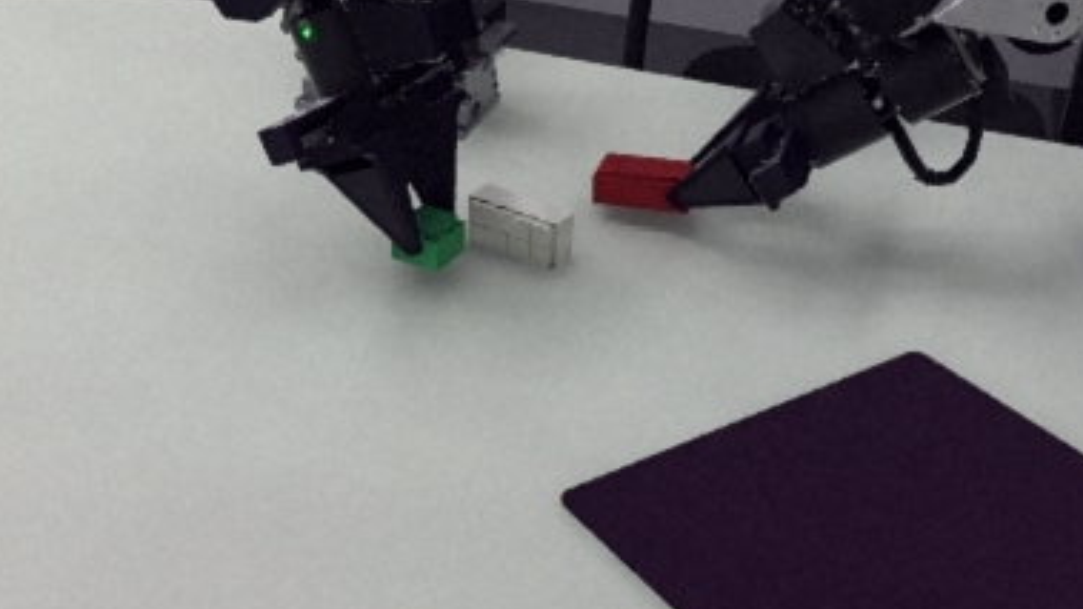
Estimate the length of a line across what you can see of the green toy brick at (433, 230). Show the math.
Physical size ≈ 3.6 cm
Edges: (422, 265), (441, 209)
Size in pixels = √((441 − 422)² + (265 − 209)²) = 59 px
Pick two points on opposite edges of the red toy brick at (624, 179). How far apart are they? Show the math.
Physical size ≈ 5.3 cm
Edges: (592, 176), (673, 185)
Size in pixels = √((673 − 592)² + (185 − 176)²) = 81 px
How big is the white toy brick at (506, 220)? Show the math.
Physical size ≈ 6.7 cm
Edges: (468, 208), (571, 242)
Size in pixels = √((571 − 468)² + (242 − 208)²) = 108 px
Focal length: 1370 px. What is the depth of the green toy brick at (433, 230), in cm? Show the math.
Distance = focal length × physical size / size in pixels = 1370 × 3.6 / 59 = 83.6 cm
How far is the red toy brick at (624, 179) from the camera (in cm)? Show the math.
Distance = focal length × physical size / size in pixels = 1370 × 5.3 / 81 = 89.6 cm
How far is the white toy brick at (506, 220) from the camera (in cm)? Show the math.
Distance = focal length × physical size / size in pixels = 1370 × 6.7 / 108 = 85.0 cm
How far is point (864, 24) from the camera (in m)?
0.767
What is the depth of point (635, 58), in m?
1.765
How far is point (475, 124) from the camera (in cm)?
100.2
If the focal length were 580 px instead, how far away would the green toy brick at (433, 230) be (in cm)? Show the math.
Distance = focal length × physical size / size in pixels = 580 × 3.6 / 59 = 35.4 cm
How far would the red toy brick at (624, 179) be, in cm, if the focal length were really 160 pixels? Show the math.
Distance = focal length × physical size / size in pixels = 160 × 5.3 / 81 = 10.5 cm
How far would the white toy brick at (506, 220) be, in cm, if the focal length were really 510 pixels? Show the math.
Distance = focal length × physical size / size in pixels = 510 × 6.7 / 108 = 31.6 cm
